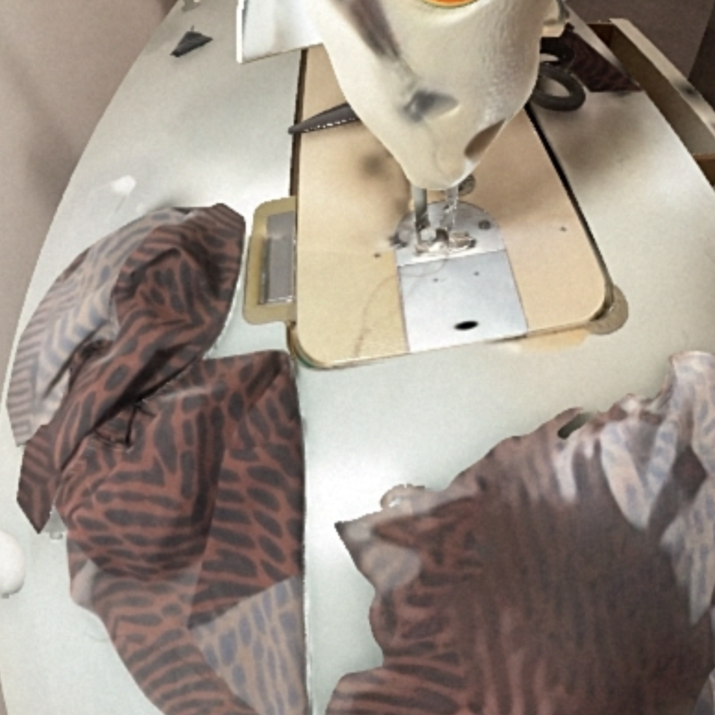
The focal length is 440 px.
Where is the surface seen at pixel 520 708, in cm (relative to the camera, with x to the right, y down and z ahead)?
(5.9, 15.0, 13.5)

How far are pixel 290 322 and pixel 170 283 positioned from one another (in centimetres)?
7.6

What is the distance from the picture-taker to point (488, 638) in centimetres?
14.8

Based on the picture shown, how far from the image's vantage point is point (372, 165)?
0.921 ft

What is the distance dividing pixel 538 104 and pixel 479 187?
0.326ft

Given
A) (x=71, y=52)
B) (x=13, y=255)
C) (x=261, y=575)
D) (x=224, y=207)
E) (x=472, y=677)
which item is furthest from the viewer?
(x=71, y=52)

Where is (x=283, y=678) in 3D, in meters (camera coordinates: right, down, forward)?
(-0.039, 0.151, 0.168)

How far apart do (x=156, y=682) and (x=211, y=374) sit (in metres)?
0.178

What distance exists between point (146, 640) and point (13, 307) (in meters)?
0.416

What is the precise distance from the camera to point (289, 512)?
7.88 inches

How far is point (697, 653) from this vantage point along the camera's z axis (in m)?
0.128

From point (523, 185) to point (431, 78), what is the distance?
17.3cm

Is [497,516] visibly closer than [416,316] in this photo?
Yes

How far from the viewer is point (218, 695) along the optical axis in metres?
0.171

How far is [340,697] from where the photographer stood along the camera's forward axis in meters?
0.157

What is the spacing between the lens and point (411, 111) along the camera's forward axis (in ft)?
0.393

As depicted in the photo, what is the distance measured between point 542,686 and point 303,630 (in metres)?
0.105

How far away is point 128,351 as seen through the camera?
21.4 centimetres

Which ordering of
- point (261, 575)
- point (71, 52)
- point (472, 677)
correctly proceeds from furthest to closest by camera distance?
point (71, 52)
point (261, 575)
point (472, 677)

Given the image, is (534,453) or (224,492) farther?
(224,492)

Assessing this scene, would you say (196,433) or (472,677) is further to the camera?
(196,433)

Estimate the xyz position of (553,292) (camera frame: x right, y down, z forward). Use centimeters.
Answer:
(10.7, -3.3, 22.2)

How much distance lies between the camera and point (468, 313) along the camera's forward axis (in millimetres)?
227
